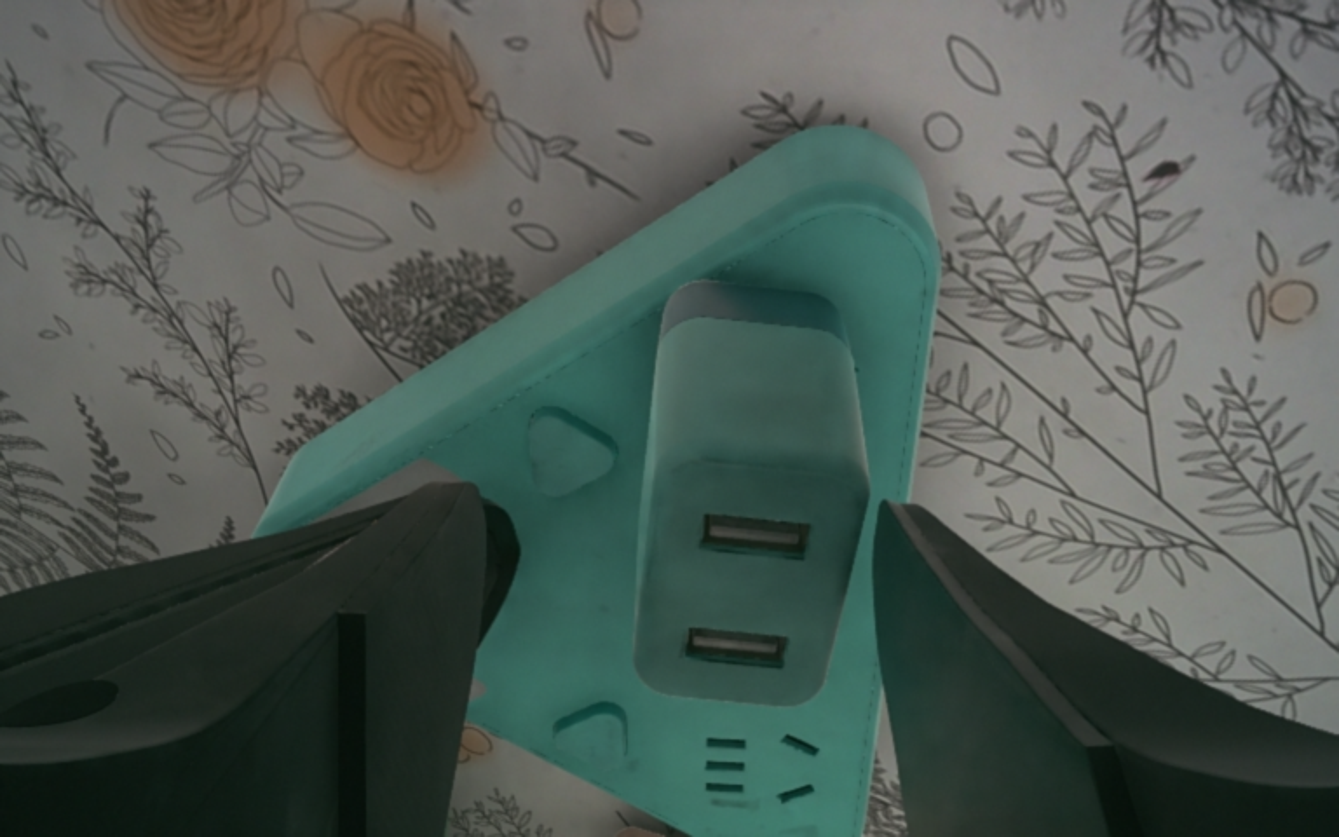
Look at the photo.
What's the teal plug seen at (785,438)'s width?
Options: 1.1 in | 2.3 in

1.1 in

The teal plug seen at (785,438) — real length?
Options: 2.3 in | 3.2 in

2.3 in

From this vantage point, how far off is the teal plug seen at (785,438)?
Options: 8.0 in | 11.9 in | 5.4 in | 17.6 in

5.4 in

